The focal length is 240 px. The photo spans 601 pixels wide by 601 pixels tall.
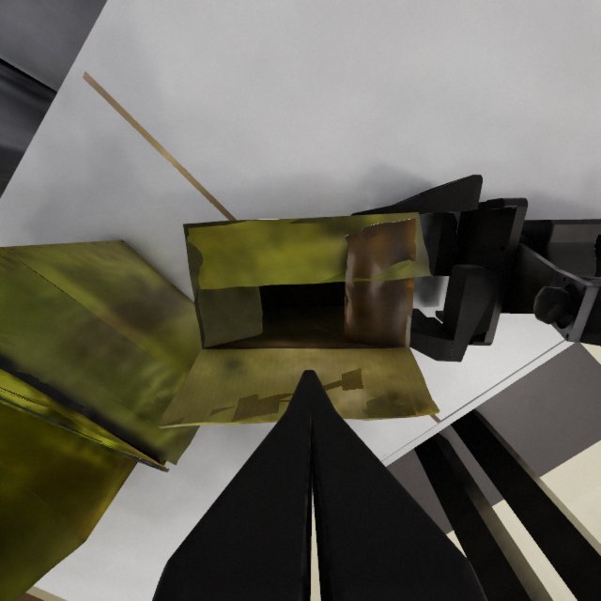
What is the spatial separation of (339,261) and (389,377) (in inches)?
2.81

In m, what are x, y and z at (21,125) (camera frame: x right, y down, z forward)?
(-0.254, -0.159, 0.218)

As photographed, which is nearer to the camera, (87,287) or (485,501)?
(87,287)

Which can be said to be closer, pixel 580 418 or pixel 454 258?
pixel 454 258

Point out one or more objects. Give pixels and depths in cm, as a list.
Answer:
- olive-green cardboard box [314, 277]: 14.2 cm

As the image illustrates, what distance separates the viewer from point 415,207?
160 millimetres

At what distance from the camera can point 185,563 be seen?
3.3 cm

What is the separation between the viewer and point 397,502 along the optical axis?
4.2 cm

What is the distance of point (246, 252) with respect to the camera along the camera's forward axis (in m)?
0.138

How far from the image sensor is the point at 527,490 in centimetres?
34.1

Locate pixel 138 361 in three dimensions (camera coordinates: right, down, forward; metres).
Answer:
(-0.109, 0.041, 0.162)

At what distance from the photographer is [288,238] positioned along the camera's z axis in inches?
5.30

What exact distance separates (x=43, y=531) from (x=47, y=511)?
1.1 cm

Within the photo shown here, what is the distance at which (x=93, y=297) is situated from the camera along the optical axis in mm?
162

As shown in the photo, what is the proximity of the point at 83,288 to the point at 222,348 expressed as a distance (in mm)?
103

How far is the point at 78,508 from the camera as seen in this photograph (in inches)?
6.74

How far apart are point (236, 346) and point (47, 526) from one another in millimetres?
167

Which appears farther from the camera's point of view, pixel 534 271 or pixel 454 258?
pixel 454 258
